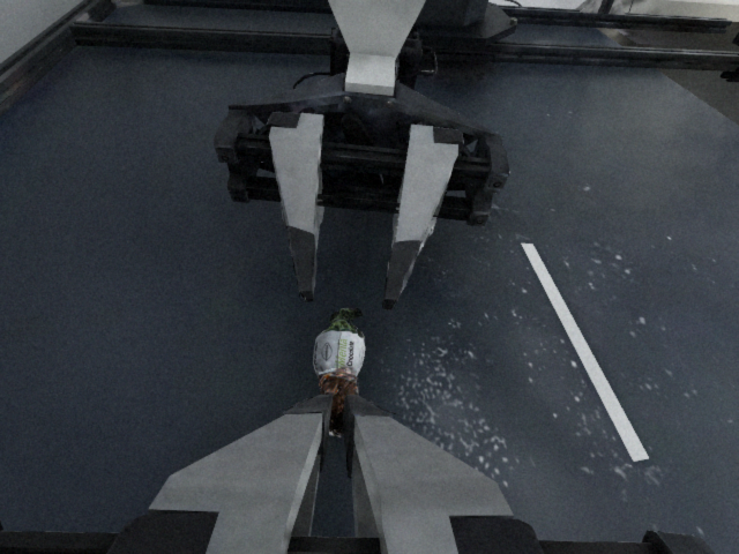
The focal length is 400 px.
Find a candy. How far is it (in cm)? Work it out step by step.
Position in the image: (327, 339)
Edges: (315, 372), (359, 372)
Span in pixels = 359 - 315 = 44 px
Physical span ~ 1.8 cm
Distance from the camera = focal length * physical span / span in pixels = 400 * 1.8 / 44 = 16.4 cm
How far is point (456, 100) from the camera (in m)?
0.437
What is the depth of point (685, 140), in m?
0.414
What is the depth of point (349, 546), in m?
0.077
